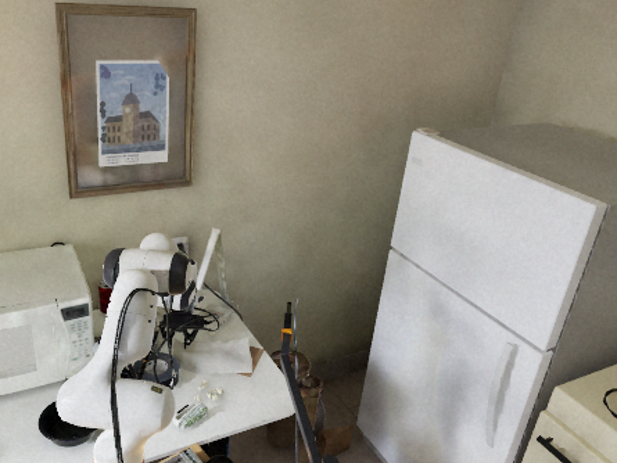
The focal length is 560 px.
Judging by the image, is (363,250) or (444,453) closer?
(444,453)

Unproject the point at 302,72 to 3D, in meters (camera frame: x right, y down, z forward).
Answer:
(-0.024, -0.629, 2.228)

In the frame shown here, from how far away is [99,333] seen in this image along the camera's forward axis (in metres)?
2.036

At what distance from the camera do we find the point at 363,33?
7.550ft

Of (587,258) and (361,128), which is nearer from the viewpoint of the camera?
(587,258)

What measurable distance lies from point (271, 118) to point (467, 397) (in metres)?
1.283

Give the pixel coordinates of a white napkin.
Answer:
(222,355)

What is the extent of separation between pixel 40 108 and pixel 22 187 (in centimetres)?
27.9

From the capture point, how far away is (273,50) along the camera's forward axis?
6.962 feet

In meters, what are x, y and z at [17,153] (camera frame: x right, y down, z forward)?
(-0.959, -0.258, 1.791)

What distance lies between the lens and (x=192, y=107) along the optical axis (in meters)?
2.025

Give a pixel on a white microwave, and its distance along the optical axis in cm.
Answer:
(33, 307), 162.2 cm

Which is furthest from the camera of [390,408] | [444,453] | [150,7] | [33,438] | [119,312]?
[390,408]

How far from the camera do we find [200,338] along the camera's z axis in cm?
207.8

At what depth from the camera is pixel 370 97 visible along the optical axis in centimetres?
245.5

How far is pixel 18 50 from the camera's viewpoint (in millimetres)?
1674

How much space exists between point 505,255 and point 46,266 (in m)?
1.501

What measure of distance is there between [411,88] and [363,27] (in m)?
0.397

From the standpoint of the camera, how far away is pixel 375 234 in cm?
282.7
